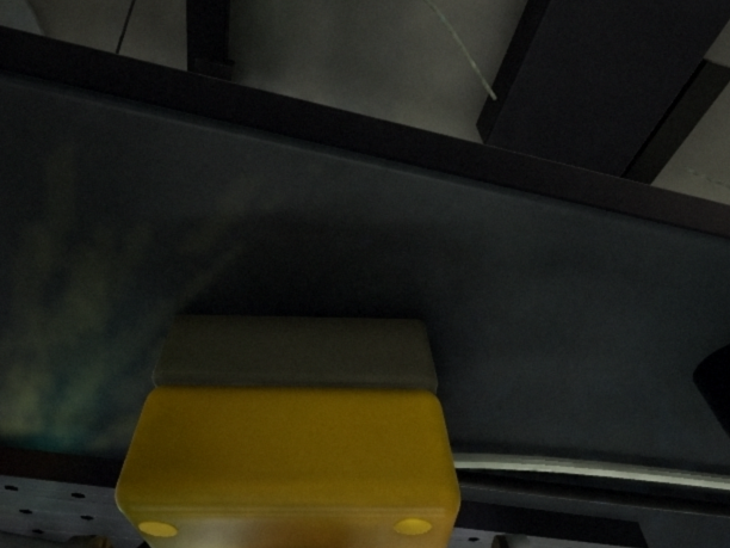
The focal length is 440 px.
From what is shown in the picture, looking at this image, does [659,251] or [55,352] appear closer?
[659,251]

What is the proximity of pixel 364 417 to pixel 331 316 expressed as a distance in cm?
3.4

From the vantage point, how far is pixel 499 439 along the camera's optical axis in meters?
0.175

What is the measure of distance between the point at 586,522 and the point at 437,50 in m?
0.758

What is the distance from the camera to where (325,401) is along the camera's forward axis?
0.350ft

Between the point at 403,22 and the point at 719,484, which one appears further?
the point at 403,22

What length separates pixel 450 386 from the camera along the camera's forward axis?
15.1 cm

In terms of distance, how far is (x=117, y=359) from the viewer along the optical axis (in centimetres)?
14.4

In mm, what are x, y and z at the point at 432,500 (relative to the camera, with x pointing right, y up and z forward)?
(14, -46, 91)

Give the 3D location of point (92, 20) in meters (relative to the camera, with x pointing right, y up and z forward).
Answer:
(-0.467, 0.434, 0.751)

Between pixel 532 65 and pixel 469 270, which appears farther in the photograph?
pixel 532 65

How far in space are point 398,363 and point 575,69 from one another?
75.9 cm

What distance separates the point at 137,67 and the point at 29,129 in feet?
0.084

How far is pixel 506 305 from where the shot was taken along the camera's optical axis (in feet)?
0.405

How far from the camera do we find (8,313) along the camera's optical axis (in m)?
0.129

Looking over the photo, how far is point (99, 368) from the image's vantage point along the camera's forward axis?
147 mm

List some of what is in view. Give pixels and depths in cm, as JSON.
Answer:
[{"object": "stop button", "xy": [230, 487], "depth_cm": 9.2}]

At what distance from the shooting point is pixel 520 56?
70.0 cm
